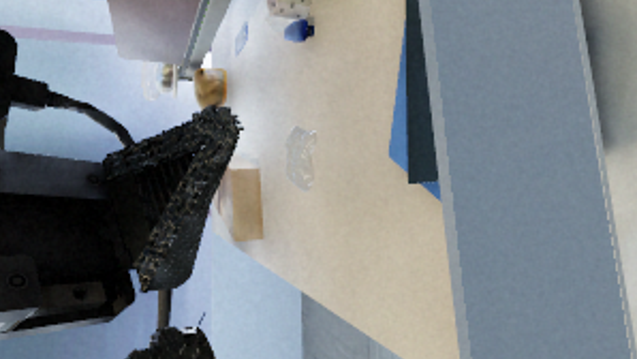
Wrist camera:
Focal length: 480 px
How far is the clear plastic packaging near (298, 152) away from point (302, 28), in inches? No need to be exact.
A string stretched from the clear plastic packaging near (298, 152) to point (302, 28) would measure 8 in.
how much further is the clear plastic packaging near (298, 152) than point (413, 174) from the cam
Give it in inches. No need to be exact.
The clear plastic packaging near (298, 152) is farther from the camera than point (413, 174) by 15 in.
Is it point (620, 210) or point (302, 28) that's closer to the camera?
Between point (620, 210) and point (302, 28), the one more in the foreground is point (620, 210).
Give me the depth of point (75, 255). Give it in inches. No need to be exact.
The distance between the lens and point (75, 255) is 9 in.
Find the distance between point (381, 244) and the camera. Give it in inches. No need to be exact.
The range from the camera to point (381, 244) is 22 in.
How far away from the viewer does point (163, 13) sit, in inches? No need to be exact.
Point (163, 13) appears at a camera distance of 48 in.
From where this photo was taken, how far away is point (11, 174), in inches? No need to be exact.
The camera depth at point (11, 174) is 9 in.
